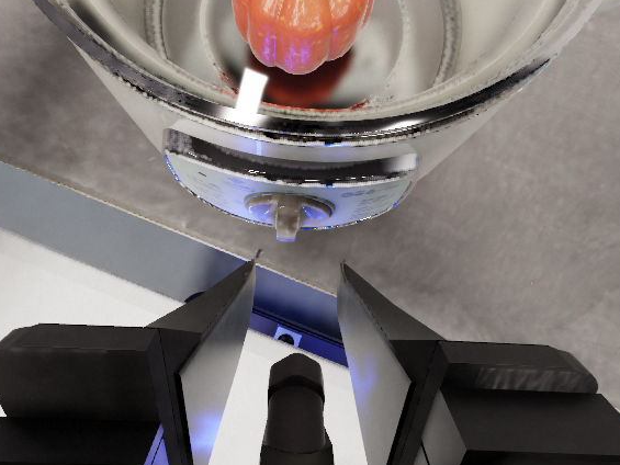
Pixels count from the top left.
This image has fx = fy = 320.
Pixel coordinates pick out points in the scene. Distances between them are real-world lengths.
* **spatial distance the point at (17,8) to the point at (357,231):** 0.310 m
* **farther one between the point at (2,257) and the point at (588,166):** the point at (588,166)
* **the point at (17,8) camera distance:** 0.244 m
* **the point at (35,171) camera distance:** 0.230 m
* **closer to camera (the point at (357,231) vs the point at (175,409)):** the point at (175,409)
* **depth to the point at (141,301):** 0.224 m
